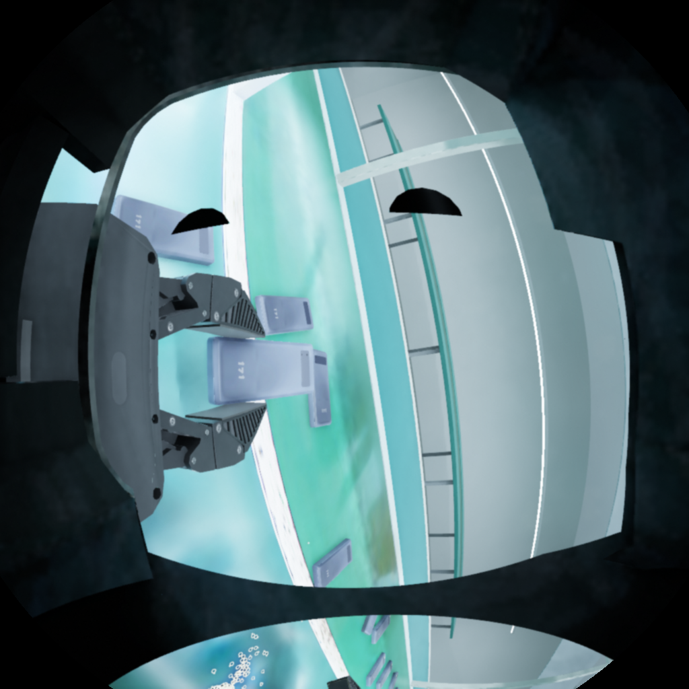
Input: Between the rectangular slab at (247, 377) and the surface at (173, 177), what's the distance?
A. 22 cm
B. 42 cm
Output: A.
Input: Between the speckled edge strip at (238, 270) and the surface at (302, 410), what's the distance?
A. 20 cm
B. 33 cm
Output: A.
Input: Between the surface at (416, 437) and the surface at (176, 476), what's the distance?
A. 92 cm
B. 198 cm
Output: A.
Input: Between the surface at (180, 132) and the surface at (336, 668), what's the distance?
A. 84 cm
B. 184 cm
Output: A.
